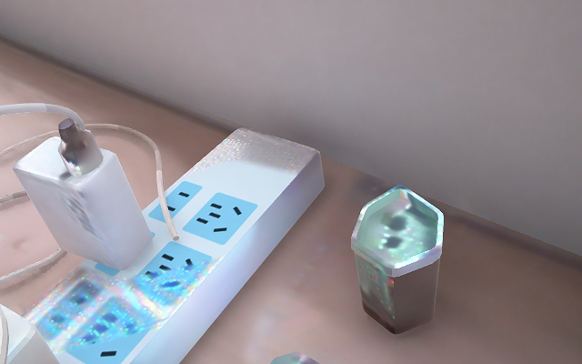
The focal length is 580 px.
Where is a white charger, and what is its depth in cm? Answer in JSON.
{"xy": [65, 202], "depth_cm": 27.5}
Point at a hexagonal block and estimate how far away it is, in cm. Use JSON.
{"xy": [382, 298], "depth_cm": 25.7}
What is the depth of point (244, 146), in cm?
36.5
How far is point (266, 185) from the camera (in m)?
0.33
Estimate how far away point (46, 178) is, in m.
0.27
